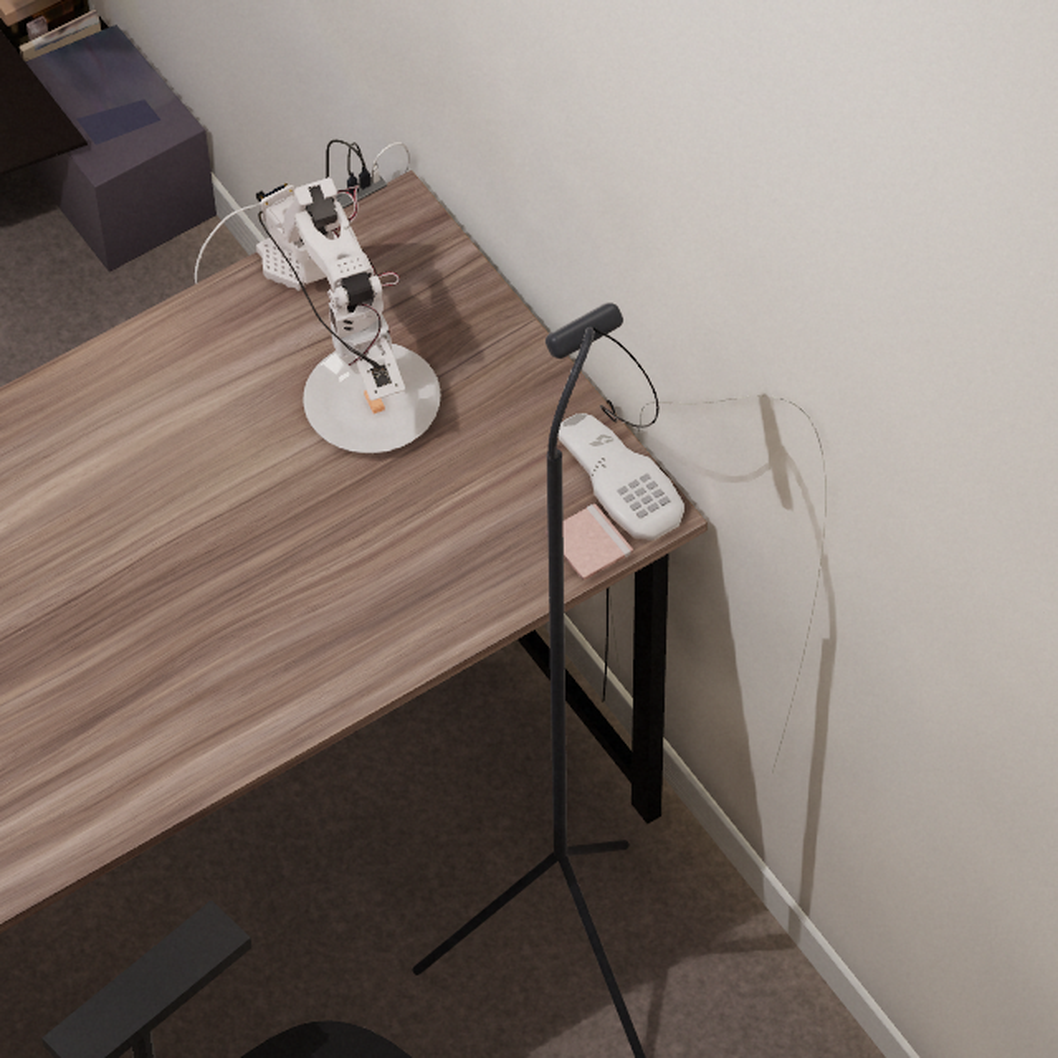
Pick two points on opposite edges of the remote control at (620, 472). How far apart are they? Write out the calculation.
Real span ≈ 8.0 cm
Edges: (596, 497), (639, 454)
Span in the image = √((639 - 596)² + (497 - 454)²) = 61 px
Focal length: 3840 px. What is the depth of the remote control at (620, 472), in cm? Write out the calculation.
Distance from the camera = focal length · real span / span in the image = 3840 · 8.0 / 61 = 503.6 cm
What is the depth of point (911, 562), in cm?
430.8
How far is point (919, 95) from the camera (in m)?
3.733
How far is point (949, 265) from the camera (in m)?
3.858
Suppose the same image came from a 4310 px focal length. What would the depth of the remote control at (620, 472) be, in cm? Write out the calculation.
Distance from the camera = focal length · real span / span in the image = 4310 · 8.0 / 61 = 565.2 cm
